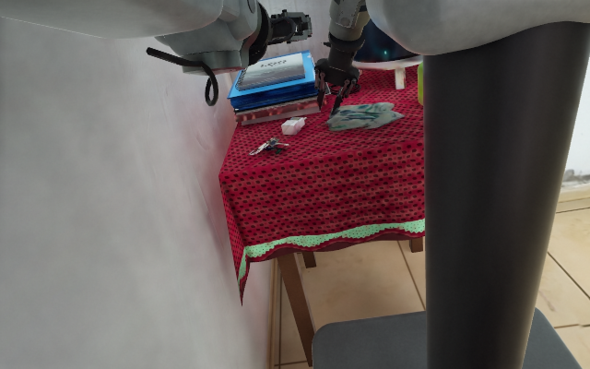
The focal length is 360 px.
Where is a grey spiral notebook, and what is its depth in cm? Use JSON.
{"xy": [297, 70], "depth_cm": 91.5}
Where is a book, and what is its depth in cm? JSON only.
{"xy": [276, 112], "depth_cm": 88.6}
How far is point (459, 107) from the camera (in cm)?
31.0
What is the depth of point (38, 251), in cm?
31.9
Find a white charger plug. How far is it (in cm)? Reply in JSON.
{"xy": [289, 124], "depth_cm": 80.3}
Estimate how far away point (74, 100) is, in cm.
40.0
